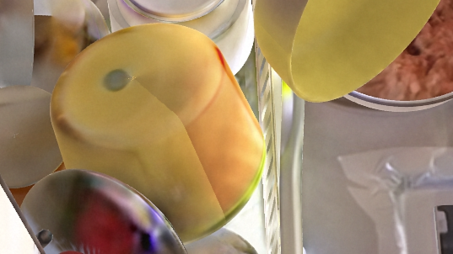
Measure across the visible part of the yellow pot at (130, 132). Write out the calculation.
Real size ≈ 16.3 cm
Opposite edges: (71, 60), (259, 181)
Apparent size = sqrt((259 - 71)^2 + (181 - 60)^2) = 224 px
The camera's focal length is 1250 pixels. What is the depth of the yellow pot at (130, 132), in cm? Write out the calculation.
Depth = focal length * real size / apparent size = 1250 * 16.3 / 224 = 91.0 cm
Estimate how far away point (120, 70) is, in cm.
89.7
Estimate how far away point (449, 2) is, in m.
1.082
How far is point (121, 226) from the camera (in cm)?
85.2
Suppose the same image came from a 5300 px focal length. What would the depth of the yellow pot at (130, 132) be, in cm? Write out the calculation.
Depth = focal length * real size / apparent size = 5300 * 16.3 / 224 = 385.7 cm
